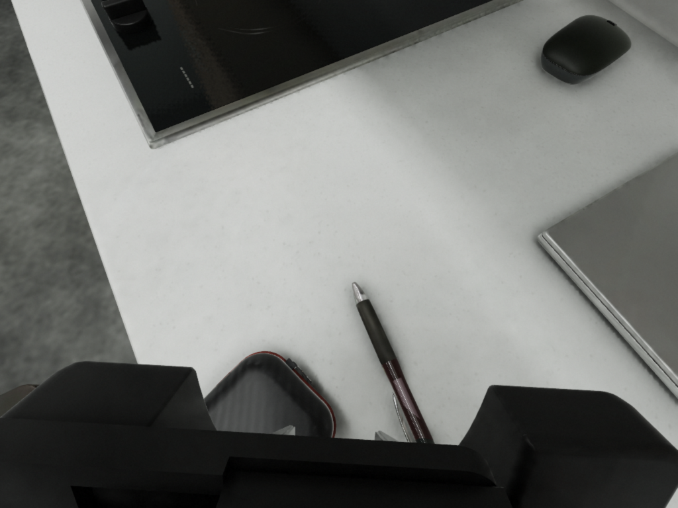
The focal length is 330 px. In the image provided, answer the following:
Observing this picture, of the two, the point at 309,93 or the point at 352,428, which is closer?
the point at 352,428

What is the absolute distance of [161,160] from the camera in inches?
11.41

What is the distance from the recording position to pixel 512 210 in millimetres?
276

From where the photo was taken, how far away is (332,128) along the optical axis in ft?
1.010

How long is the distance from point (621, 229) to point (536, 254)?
0.061 m

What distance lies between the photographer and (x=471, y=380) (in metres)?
0.223

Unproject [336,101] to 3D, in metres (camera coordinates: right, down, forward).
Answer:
(-0.003, -0.150, 0.321)

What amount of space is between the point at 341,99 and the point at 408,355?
247 millimetres

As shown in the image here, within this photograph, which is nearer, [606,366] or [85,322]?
[606,366]

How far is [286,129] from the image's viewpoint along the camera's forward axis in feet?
1.005

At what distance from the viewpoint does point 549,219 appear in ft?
0.896

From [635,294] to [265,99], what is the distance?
340 mm

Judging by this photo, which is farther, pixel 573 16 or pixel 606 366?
pixel 573 16

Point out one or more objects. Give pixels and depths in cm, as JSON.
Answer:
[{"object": "black computer mouse", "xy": [569, 60], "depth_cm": 31.7}, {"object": "dark red pen", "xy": [416, 421], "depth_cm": 20.2}]

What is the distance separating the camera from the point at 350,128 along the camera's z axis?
1.011 feet

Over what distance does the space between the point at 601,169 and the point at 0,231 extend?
1.759m

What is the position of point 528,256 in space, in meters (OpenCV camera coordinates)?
(0.150, 0.002, 0.260)

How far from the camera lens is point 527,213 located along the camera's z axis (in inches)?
10.84
